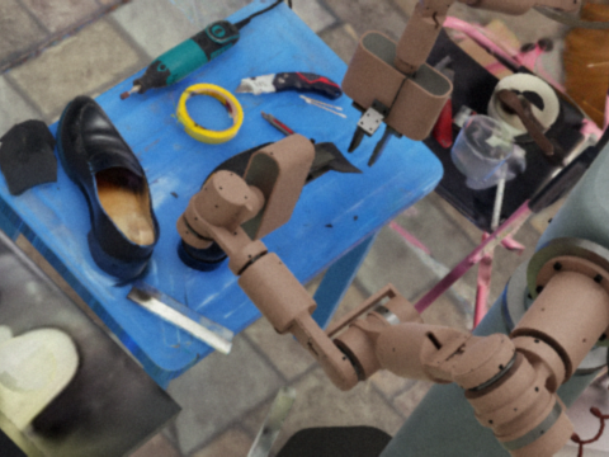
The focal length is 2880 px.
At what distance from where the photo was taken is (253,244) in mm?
3866

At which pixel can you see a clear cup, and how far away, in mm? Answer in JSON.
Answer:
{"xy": [475, 144], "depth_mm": 4794}

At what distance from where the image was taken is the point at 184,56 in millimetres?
4366

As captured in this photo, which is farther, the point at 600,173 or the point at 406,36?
the point at 406,36

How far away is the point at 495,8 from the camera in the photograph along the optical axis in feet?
13.481

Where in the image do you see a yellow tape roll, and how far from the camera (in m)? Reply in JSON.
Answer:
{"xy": [237, 109], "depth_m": 4.380}

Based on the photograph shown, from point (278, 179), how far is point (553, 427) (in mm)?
657

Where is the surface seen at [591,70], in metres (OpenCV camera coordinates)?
(0.538, -0.296, 5.395)

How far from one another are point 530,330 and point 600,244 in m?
0.158

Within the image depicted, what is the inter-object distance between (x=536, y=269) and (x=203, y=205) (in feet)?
1.549

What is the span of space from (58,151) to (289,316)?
1.908 feet

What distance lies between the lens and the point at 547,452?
3.538 m

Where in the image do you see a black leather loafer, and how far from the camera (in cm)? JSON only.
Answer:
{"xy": [117, 243], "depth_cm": 412.1}

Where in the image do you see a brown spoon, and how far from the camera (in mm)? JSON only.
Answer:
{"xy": [537, 135], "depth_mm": 4784}

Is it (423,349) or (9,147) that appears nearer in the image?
(423,349)

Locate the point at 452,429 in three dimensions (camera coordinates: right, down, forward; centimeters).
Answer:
(21.4, 29.1, 416.4)

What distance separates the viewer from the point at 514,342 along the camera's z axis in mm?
3579

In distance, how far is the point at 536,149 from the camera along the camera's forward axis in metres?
4.838

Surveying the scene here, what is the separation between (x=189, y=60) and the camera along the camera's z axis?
4.370 metres

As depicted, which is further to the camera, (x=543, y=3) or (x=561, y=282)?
(x=543, y=3)

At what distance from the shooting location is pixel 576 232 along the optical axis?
144.51 inches
